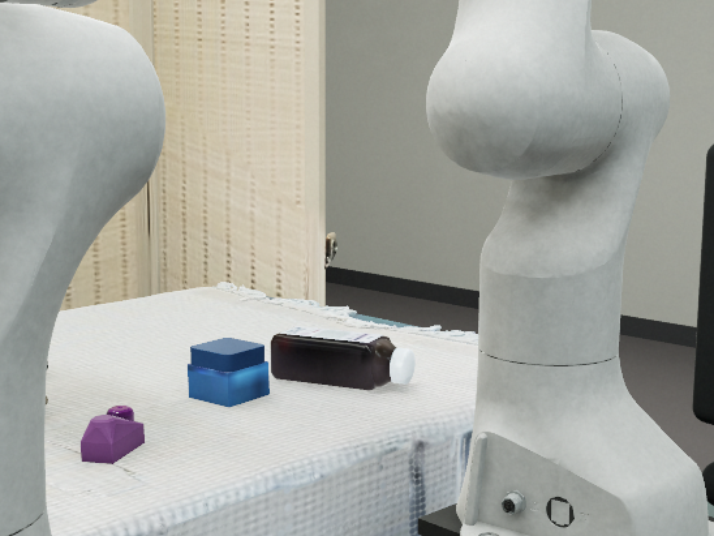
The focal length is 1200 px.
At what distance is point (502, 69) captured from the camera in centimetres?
79.3

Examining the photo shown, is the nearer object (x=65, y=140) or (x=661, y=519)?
(x=65, y=140)

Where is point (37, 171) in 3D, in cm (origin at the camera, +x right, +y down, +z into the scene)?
(-14.6, -4.4, 55.4)

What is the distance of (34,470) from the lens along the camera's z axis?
58.5 centimetres

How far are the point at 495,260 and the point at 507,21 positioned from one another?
0.18m

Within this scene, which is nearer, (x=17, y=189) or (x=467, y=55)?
(x=17, y=189)

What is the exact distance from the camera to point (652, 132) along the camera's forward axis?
921mm

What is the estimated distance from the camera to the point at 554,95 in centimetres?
80.1

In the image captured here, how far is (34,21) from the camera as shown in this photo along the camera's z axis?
0.57 metres

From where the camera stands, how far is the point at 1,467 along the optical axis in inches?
22.13

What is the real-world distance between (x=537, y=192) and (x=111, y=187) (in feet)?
1.42

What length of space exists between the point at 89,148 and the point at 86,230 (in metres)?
0.04

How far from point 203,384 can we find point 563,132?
0.62 m

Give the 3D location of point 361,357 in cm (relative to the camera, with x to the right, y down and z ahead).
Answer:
(0.5, 10.0, 133.5)

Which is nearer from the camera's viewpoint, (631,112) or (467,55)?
(467,55)

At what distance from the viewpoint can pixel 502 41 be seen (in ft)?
2.63

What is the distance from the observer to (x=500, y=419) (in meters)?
0.90
